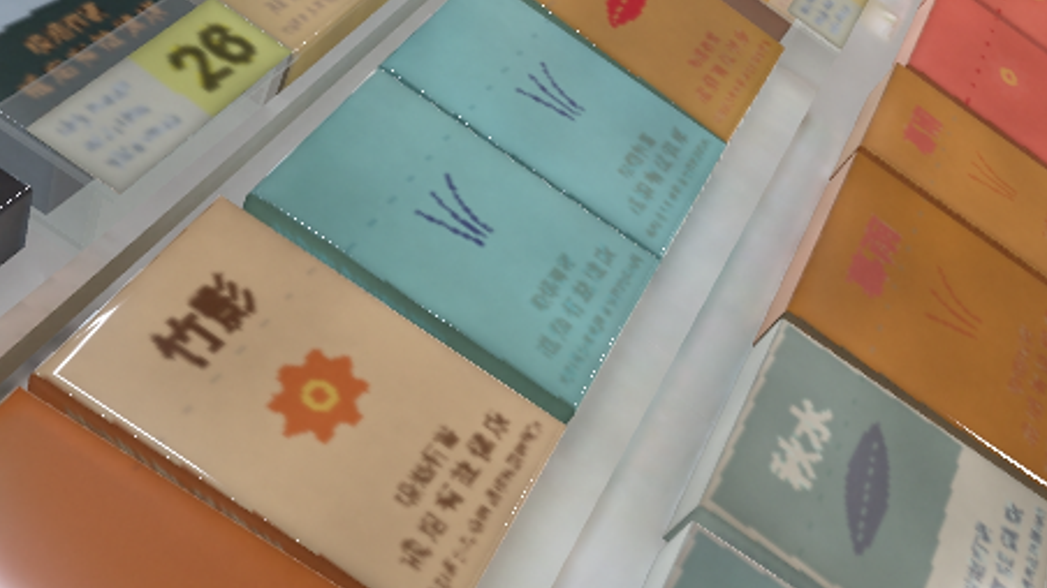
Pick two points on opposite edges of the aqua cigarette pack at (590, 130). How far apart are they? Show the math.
Actual span ≈ 8.1 cm
Opposite edges: (428, 18), (694, 202)
Span in pixels = √((694 − 428)² + (202 − 18)²) = 323 px
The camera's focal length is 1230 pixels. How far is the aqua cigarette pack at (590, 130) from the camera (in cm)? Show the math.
Distance from the camera = focal length × actual span ÷ span in pixels = 1230 × 8.1 ÷ 323 = 30.8 cm
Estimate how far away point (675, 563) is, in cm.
25.2
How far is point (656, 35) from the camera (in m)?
0.345
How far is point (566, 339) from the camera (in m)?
0.268
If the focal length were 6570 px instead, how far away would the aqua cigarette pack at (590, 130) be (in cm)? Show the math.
Distance from the camera = focal length × actual span ÷ span in pixels = 6570 × 8.1 ÷ 323 = 164.8 cm
